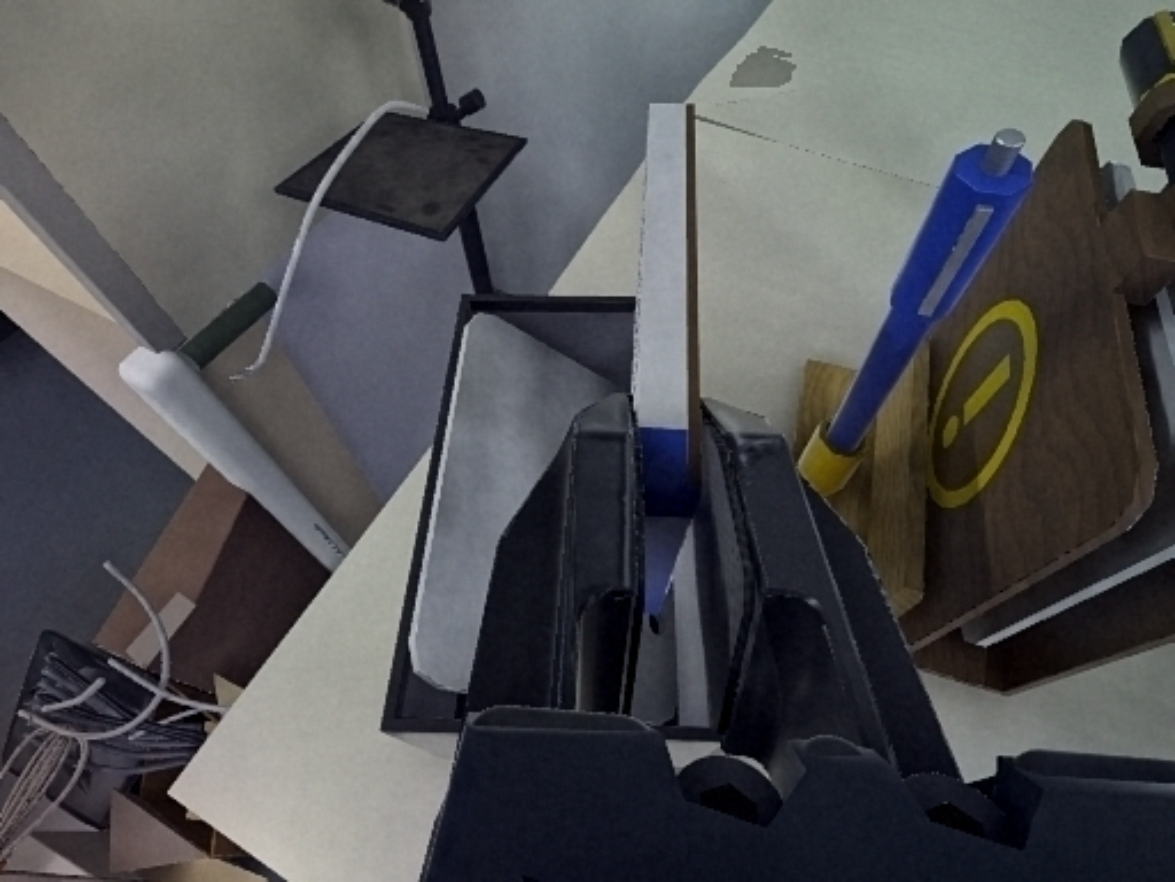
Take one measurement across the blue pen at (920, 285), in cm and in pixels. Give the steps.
Real size ≈ 1.5 cm
Edge pixels: (899, 272), (954, 307)
Apparent size = sqrt((954 - 899)^2 + (307 - 272)^2) = 65 px
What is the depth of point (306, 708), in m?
0.202
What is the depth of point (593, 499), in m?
0.068
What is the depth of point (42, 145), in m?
0.394
